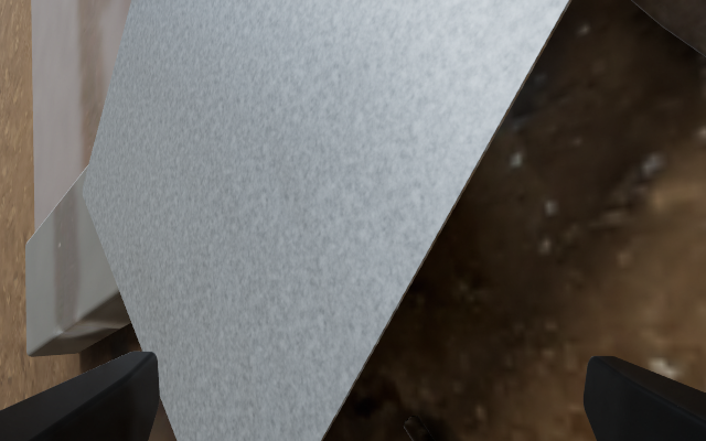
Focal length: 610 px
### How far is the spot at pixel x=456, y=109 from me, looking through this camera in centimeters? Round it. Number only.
18

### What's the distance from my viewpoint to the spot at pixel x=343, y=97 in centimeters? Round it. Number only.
22

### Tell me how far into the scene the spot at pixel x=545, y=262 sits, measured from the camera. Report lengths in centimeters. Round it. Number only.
21

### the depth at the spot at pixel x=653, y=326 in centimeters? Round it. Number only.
18

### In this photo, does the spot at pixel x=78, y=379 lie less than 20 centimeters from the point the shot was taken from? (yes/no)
yes

